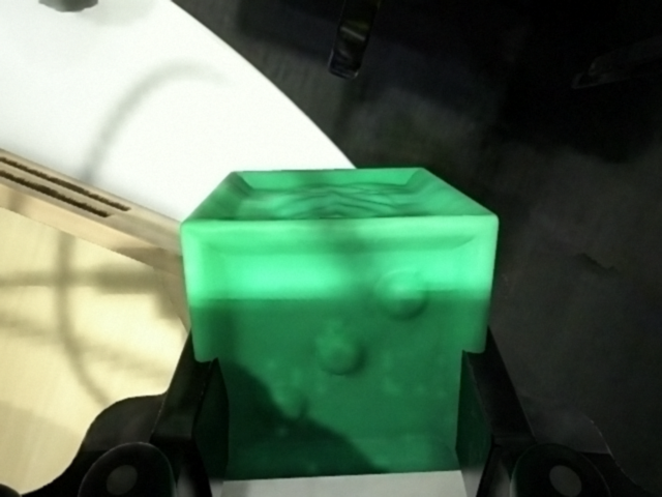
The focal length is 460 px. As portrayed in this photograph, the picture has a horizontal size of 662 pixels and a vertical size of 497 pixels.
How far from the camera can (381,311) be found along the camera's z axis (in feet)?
0.278

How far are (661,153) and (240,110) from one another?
106.2 centimetres

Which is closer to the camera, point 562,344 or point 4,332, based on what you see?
point 4,332

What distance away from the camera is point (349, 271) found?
8.2cm

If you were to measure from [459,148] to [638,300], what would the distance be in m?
0.540

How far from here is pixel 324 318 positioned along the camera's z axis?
8.5 cm

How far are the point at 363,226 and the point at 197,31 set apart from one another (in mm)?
185

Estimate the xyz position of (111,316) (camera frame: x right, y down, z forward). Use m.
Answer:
(-0.113, 0.035, 0.239)

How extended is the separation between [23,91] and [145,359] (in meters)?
0.143

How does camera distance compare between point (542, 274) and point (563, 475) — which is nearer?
point (563, 475)

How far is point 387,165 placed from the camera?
96.5 cm

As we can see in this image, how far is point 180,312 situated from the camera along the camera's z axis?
0.624 feet

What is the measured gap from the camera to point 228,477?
0.092 metres

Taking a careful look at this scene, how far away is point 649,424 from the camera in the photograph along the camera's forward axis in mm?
1106

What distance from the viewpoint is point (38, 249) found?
0.231 metres

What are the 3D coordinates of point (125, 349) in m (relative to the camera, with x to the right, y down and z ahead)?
(-0.107, 0.053, 0.243)

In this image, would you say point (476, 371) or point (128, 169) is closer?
point (476, 371)

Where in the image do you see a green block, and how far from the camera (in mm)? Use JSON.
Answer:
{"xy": [333, 352], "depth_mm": 85}
